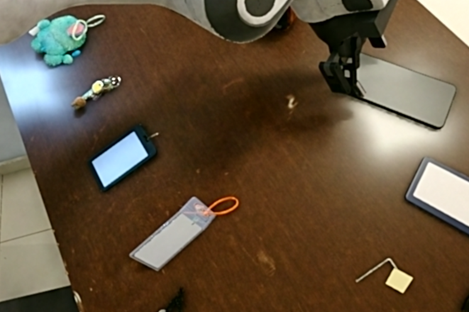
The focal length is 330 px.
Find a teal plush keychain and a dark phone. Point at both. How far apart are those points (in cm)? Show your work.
Teal plush keychain: pixel (73, 35), depth ≈ 61.1 cm
Dark phone: pixel (406, 88), depth ≈ 52.6 cm
Gap across the image ≈ 58.6 cm
Depth gap = 61.1 − 52.6 = 8.5 cm
Distance = √(gap across the image² + depth gap²) = √(58.6² + 8.5²) = 59.2 cm
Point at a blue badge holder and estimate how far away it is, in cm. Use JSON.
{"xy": [443, 198], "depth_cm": 46.8}
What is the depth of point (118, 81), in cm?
61.8
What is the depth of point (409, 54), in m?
0.557
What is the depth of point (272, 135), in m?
0.541
